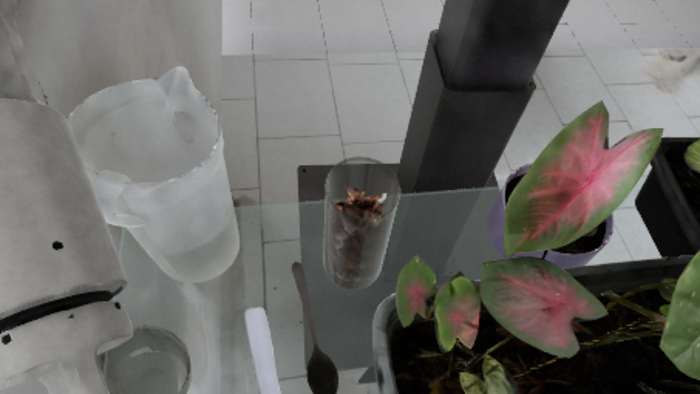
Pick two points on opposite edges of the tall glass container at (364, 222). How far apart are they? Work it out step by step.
Physical size ≈ 7.5 cm
Edges: (324, 221), (392, 223)
Size in the image = √((392 − 324)² + (223 − 221)²) = 68 px
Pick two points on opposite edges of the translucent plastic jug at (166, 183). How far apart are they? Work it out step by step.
Physical size ≈ 23.9 cm
Edges: (129, 82), (203, 280)
Size in the image = √((203 − 129)² + (280 − 82)²) = 211 px
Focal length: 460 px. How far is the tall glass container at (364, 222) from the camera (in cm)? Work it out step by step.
Depth = focal length × physical size ÷ size in the image = 460 × 7.5 ÷ 68 = 50.7 cm
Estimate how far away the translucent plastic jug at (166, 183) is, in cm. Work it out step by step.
Depth = focal length × physical size ÷ size in the image = 460 × 23.9 ÷ 211 = 52.1 cm
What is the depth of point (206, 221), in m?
0.48
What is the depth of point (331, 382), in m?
0.54
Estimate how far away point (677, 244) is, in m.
0.64
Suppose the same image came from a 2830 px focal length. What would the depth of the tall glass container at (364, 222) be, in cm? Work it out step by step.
Depth = focal length × physical size ÷ size in the image = 2830 × 7.5 ÷ 68 = 312.1 cm
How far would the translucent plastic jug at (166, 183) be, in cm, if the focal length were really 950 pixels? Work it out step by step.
Depth = focal length × physical size ÷ size in the image = 950 × 23.9 ÷ 211 = 107.6 cm
